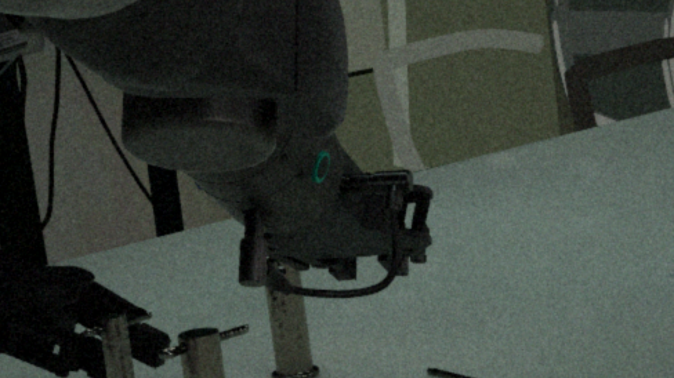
The straight-line distance between the thick silver metal pin at 293,355 and the thin silver metal pin at 119,363 is 0.12 metres.
The straight-line distance between point 207,371 and the cotter pin at 457,377 is 0.16 metres.
The straight-line distance between point 492,273 and point 647,313 is 0.17 metres.
The straight-line distance between point 569,360 and point 663,313 is 0.10 metres.
The straight-line distance between point 376,345 and point 102,295 is 0.15 metres.
The camera sees the thick silver metal pin at 293,355 at a depth of 1.27 metres.
The thin silver metal pin at 119,363 sits 1.19 metres from the camera.
